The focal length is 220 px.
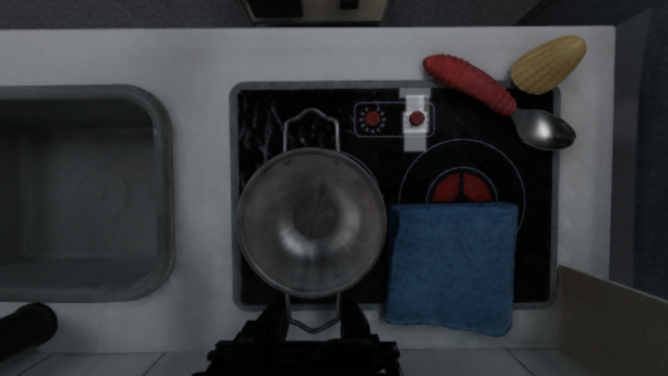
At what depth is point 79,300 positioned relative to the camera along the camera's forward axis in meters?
0.188

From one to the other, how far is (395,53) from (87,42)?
0.262 meters

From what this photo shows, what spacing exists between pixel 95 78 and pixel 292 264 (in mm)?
230

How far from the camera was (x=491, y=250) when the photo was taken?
180 millimetres

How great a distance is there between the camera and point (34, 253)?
0.256 m

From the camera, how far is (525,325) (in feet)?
0.637

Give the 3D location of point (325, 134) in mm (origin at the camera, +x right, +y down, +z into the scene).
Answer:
(-7, -45, 186)

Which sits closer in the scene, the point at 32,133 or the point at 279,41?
the point at 279,41

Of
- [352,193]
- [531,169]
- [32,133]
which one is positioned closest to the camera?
[352,193]

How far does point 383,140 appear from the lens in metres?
0.186

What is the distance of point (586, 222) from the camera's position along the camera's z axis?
19.2 centimetres

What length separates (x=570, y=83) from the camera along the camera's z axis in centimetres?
19.0

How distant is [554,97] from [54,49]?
1.391 ft

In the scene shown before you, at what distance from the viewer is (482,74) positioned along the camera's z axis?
0.172m

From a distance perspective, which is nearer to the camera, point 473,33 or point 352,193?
point 352,193

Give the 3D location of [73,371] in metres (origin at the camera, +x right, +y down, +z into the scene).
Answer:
(-0.205, 0.145, 0.175)

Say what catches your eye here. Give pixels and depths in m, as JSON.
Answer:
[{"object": "silver wok", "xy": [306, 220], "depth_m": 0.172}, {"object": "red spoon", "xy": [547, 135], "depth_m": 0.183}, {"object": "blue towel", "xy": [456, 264], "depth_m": 0.180}]

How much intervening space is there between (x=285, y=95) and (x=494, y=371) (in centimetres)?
27.4
